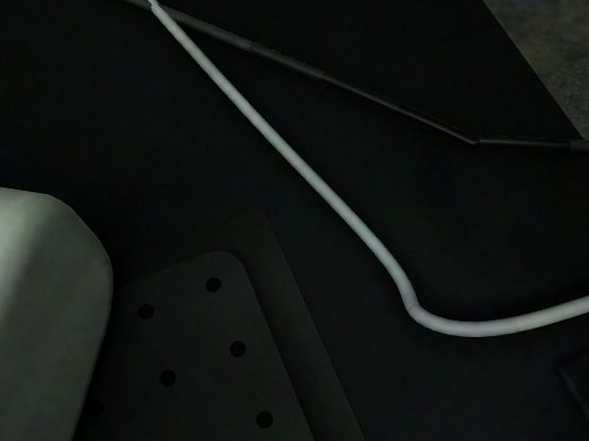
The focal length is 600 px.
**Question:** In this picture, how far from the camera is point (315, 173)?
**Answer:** 24.5 centimetres

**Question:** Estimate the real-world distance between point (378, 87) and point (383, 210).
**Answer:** 6.0 centimetres

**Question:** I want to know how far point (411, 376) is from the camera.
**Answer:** 21.6 centimetres

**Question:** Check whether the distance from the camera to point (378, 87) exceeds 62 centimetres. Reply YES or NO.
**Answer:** NO

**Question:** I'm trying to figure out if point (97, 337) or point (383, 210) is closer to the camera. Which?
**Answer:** point (97, 337)

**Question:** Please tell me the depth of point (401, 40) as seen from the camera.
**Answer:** 27.7 centimetres

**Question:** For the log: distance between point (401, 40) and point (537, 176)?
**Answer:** 8.8 centimetres

